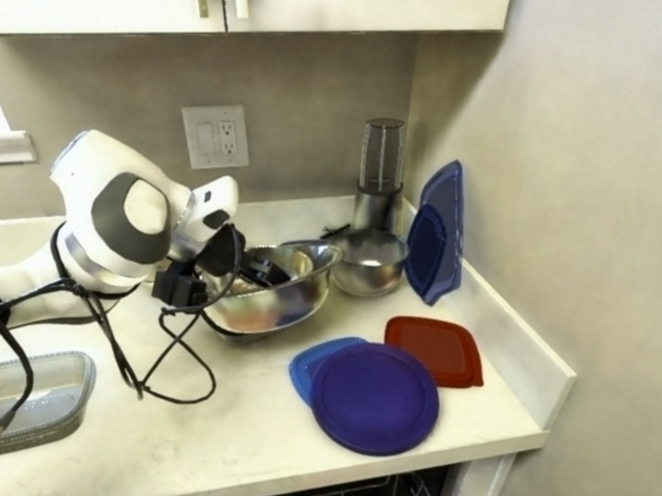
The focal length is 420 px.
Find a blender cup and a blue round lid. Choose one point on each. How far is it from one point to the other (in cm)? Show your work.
Blender cup: at (381, 153), depth ≈ 84.4 cm
Blue round lid: at (359, 416), depth ≈ 58.8 cm
Offset in the image plane ≈ 46.8 cm
Depth offset = 84.4 − 58.8 = 25.6 cm
Distance = √(offset in the image plane² + depth offset²) = √(46.8² + 25.6²) = 53.3 cm
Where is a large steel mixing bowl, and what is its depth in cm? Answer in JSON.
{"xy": [288, 295], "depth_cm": 61.1}
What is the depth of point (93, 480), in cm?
52.7
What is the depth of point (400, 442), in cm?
55.6
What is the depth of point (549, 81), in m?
0.52
